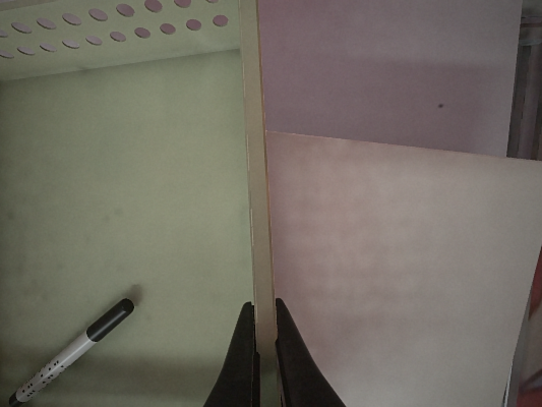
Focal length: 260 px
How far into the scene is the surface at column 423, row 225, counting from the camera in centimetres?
Estimated at 17 cm.
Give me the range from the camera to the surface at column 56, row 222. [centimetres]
I'd say 16 cm.
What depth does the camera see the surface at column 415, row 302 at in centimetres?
I'd estimate 17 cm.
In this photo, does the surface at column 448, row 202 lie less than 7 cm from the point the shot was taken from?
no
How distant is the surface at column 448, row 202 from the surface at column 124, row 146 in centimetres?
Estimated: 20 cm.
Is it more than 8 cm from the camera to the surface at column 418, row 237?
yes
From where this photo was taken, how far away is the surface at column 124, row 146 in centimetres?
Close to 16 cm.
